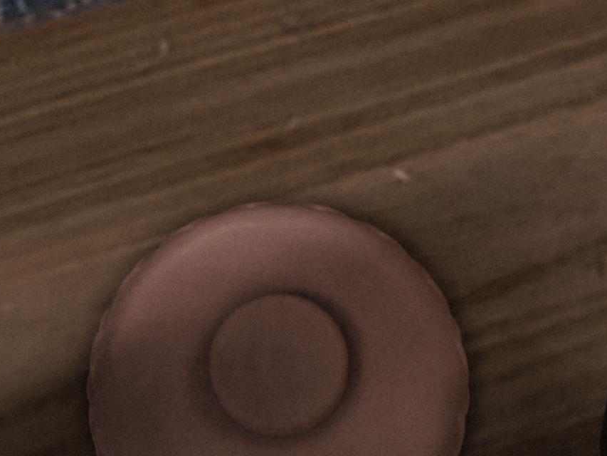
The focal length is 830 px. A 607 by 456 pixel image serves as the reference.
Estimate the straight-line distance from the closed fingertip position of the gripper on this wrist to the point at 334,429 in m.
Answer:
0.058

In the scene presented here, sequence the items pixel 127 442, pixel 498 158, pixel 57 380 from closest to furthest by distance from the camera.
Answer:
pixel 127 442 → pixel 57 380 → pixel 498 158

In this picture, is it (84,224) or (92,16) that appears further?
(92,16)

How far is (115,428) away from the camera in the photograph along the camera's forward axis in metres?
0.157

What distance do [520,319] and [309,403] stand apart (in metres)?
0.059

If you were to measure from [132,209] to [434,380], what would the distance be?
7.9 centimetres

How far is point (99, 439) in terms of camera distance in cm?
15.9

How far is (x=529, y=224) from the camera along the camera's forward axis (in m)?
0.193

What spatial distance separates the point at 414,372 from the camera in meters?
0.162

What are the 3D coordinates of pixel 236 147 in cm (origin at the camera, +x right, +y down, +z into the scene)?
(-1.6, -1.9, 19.8)

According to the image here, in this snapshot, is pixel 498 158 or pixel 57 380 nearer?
pixel 57 380

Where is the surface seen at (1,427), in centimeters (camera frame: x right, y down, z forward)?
(-6.3, 4.1, 17.2)

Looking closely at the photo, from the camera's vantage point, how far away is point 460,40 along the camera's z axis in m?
0.211

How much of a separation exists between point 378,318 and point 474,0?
97mm

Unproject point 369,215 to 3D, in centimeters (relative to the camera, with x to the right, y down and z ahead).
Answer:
(1.5, -0.3, 19.3)

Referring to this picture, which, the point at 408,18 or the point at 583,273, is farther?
the point at 408,18

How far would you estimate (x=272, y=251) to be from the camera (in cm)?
17.0

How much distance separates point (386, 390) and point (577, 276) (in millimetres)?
58

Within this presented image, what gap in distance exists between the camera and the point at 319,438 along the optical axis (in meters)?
0.156

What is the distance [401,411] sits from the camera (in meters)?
0.159

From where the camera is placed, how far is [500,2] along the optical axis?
0.216 meters

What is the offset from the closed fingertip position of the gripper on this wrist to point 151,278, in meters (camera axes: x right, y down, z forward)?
(-0.024, -0.013, 0.066)

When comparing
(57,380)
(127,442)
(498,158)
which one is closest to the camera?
(127,442)

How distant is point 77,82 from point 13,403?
0.258 ft

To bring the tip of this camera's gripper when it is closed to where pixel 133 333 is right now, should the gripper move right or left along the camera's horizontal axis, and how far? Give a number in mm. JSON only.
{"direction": "left", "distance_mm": 27}

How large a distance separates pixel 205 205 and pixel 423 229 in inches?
1.99

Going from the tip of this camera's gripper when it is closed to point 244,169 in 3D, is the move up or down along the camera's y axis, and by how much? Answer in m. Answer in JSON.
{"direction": "up", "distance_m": 0.037}
